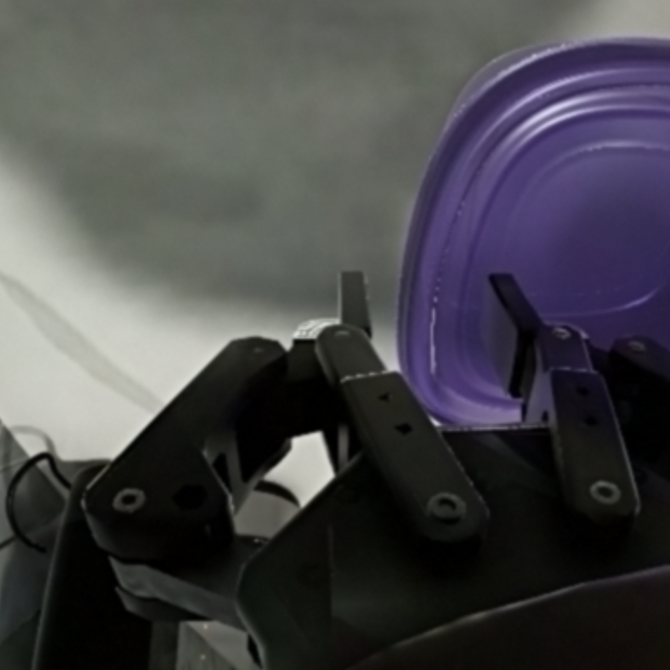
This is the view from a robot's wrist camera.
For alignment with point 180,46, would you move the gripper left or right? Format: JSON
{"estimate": "left"}
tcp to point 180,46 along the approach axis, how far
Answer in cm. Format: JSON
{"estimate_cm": 4.3}
